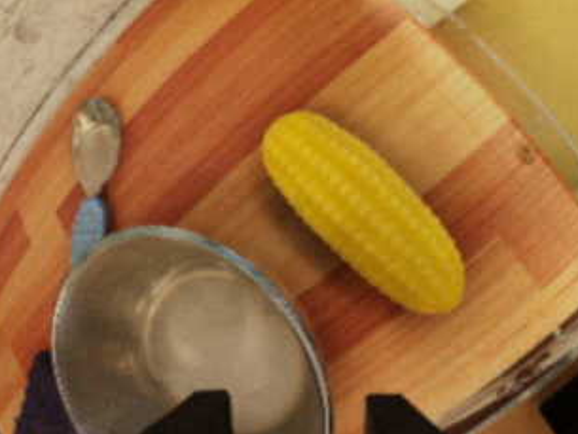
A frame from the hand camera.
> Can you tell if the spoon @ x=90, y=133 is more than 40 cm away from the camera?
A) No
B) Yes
A)
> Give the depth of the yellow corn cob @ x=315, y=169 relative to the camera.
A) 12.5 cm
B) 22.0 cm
A)
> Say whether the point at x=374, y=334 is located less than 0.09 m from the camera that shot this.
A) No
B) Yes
A)
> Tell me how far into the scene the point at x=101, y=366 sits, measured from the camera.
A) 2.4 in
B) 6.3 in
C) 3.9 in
B)
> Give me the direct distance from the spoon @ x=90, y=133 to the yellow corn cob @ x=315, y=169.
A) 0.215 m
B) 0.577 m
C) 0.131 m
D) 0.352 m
C)
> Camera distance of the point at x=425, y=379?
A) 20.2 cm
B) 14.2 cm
B)
